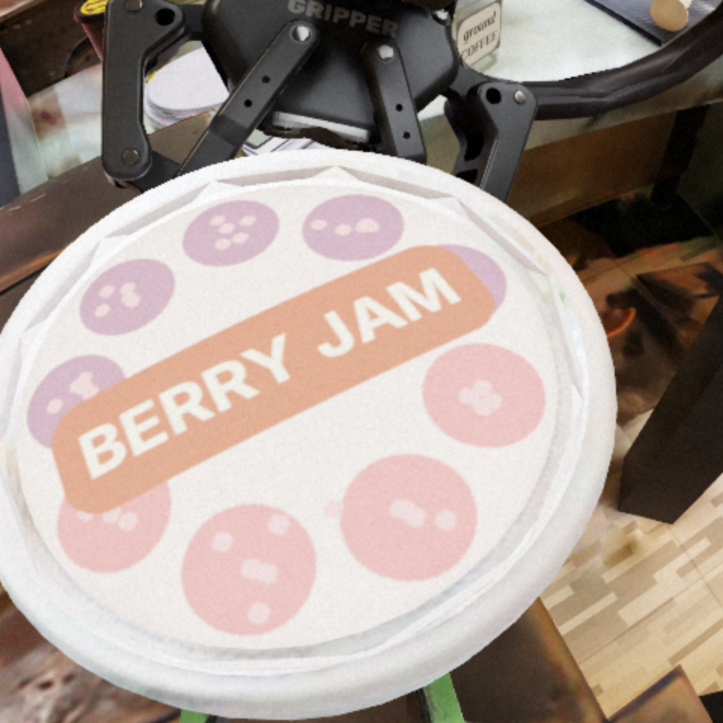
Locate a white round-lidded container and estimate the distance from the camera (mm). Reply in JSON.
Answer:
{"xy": [448, 609], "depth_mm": 92}

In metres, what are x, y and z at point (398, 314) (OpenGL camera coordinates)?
(0.007, 0.010, -0.130)

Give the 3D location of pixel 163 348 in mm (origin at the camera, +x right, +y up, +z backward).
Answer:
(-40, 4, -129)

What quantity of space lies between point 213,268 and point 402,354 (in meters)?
0.049

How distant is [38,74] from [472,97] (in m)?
0.709

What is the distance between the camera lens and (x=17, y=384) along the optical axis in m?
0.128

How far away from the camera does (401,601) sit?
96 mm

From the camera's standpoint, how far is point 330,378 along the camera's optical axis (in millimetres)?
122

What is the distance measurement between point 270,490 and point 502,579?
4.2 centimetres

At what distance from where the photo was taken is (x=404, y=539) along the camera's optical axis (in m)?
0.102

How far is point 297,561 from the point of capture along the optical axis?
0.331 ft

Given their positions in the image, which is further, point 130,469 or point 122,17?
point 122,17

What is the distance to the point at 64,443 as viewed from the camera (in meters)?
0.117

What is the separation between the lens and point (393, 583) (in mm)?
98

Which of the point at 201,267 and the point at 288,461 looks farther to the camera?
the point at 201,267

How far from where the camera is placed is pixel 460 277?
0.444 feet
